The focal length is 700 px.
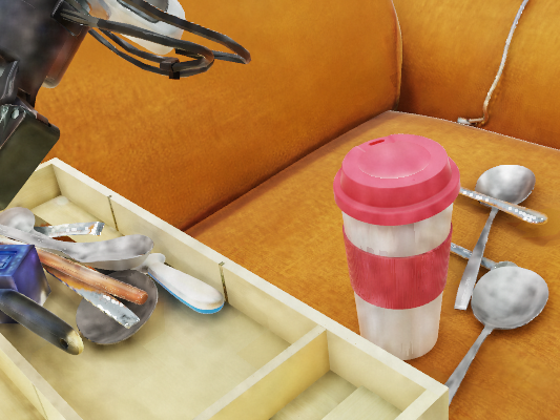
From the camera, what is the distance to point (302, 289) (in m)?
0.696

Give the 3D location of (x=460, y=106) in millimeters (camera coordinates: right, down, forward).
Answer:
(247, -142, 967)

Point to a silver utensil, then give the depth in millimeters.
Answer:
(118, 310), 481 millimeters

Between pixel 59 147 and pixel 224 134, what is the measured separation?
0.204m

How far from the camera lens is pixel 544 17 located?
0.892 m

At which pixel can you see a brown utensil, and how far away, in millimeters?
(115, 289), 493 millimeters

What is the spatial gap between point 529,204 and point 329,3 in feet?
1.202

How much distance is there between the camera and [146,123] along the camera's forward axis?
29.82 inches

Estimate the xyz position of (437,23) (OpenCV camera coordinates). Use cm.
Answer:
(22.0, -26.0, 98.4)

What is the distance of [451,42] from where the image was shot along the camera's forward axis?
0.970 m

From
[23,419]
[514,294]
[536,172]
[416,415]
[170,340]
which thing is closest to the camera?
[416,415]

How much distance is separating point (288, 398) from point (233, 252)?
352 millimetres

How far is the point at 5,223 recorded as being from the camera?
0.575 metres

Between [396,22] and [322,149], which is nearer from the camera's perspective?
[322,149]

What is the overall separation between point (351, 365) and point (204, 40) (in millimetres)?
487

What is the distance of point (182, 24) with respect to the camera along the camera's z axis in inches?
14.27

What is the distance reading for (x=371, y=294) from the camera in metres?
0.564

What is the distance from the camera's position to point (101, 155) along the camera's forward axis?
0.728m

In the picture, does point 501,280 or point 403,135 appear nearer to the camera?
point 403,135
